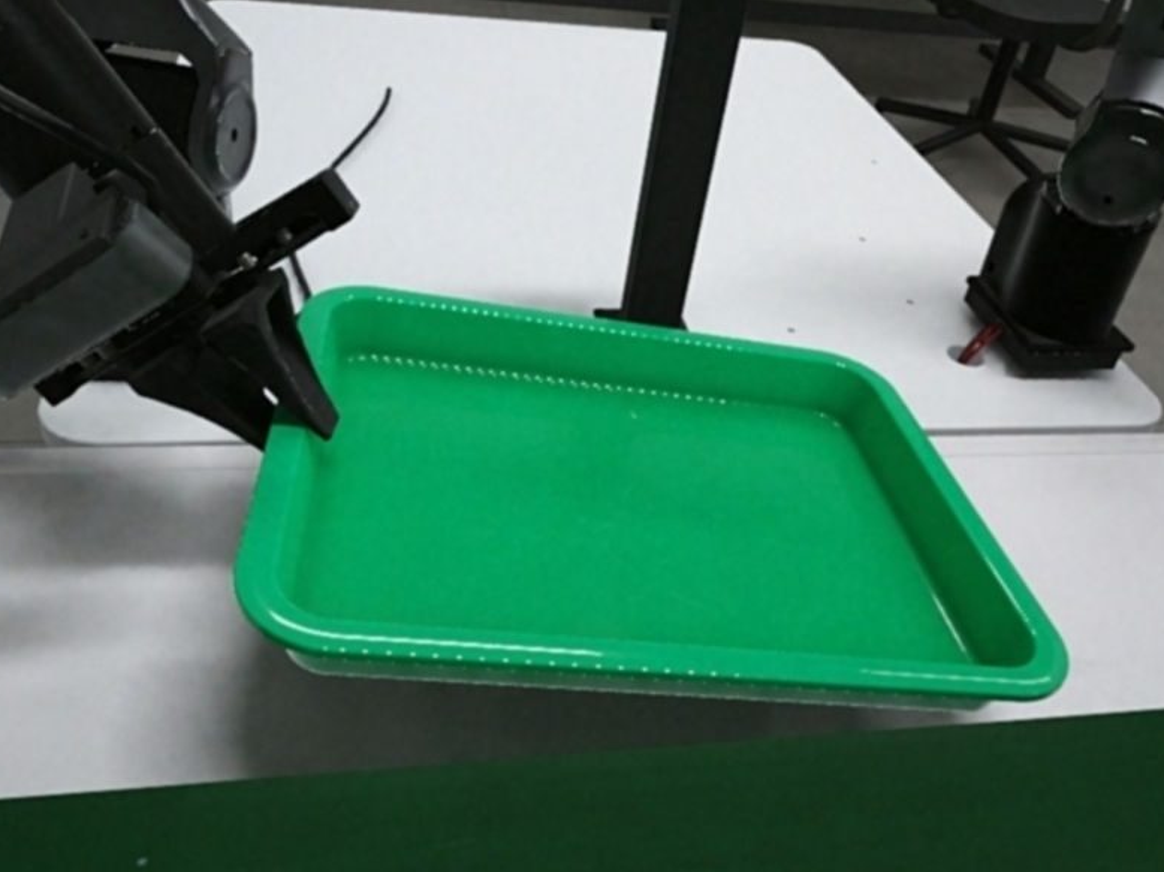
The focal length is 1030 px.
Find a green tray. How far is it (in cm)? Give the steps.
Location: (727, 513)
Endpoints: (257, 474), (981, 517)
Size in the image = sqrt((981 - 257)^2 + (517 - 474)^2) = 725 px
Physical size: about 31.3 cm
Depth = focal length * physical size / size in the image = 1030 * 31.3 / 725 = 44.5 cm
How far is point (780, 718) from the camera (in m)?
0.433
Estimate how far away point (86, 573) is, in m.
0.446
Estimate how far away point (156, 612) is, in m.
0.434
